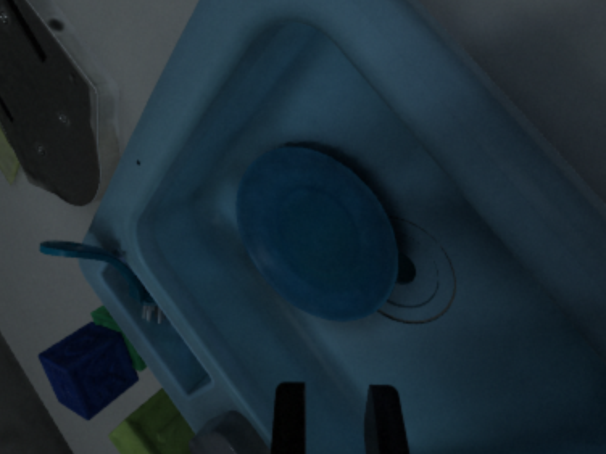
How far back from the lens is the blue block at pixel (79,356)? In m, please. Around 0.396 m
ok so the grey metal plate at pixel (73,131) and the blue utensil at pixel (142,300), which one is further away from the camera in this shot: The grey metal plate
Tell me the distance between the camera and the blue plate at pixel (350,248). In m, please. Around 0.229 m
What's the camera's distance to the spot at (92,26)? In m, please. Around 0.341 m
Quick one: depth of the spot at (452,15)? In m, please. Around 0.193 m
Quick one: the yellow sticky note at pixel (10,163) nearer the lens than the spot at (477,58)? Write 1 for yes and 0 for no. 0
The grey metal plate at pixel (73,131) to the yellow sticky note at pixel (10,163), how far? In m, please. Around 0.207 m
